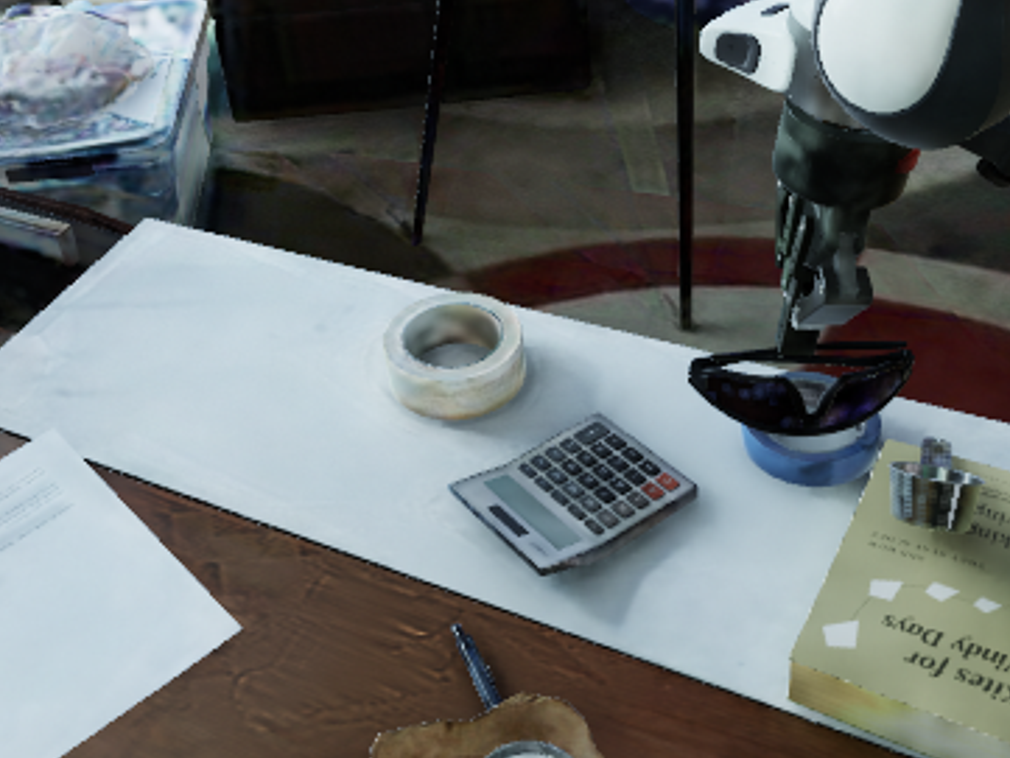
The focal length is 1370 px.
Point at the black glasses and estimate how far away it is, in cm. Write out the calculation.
Location: (754, 409)
Edges: (693, 388), (900, 388)
Apparent size = 900 − 693 = 207 px
Physical size ≈ 12.5 cm
Distance from the camera = focal length × physical size / apparent size = 1370 × 12.5 / 207 = 82.7 cm
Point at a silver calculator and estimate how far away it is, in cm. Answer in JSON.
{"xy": [608, 490], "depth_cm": 95.3}
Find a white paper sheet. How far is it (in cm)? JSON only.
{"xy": [32, 552], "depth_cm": 100.3}
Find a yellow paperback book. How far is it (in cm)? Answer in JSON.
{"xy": [910, 655], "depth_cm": 78.6}
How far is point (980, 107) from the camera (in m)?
0.570
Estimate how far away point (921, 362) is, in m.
1.612
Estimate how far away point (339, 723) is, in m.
0.845
